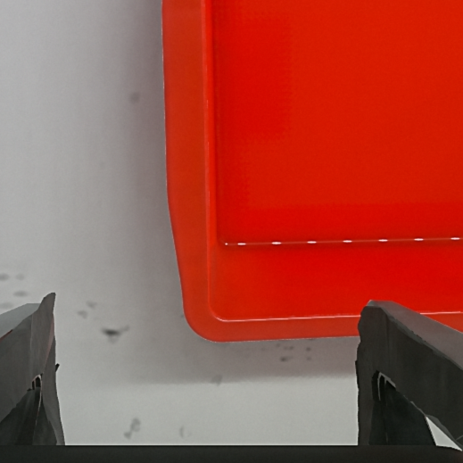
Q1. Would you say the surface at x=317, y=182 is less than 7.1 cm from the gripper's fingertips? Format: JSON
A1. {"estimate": false}

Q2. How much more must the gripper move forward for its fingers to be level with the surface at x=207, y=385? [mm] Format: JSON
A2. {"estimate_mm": 152}

